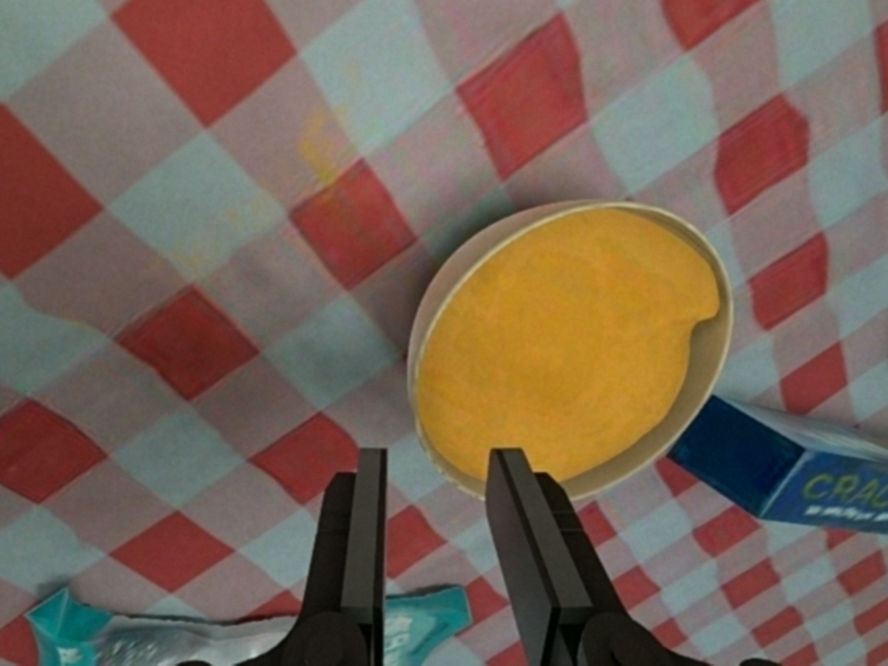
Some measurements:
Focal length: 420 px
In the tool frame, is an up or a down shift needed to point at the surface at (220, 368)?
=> down
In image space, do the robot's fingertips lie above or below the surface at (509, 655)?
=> above
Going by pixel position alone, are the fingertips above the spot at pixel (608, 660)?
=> yes
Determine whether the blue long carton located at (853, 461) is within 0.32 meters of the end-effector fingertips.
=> yes
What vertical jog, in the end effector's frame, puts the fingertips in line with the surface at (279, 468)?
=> down 0.078 meters
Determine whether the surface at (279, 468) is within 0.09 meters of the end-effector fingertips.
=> no
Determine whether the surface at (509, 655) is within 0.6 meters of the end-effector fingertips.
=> yes
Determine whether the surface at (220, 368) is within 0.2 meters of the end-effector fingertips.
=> yes
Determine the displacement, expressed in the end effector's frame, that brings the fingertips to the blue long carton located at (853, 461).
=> right 0.226 meters, down 0.082 meters, forward 0.096 meters
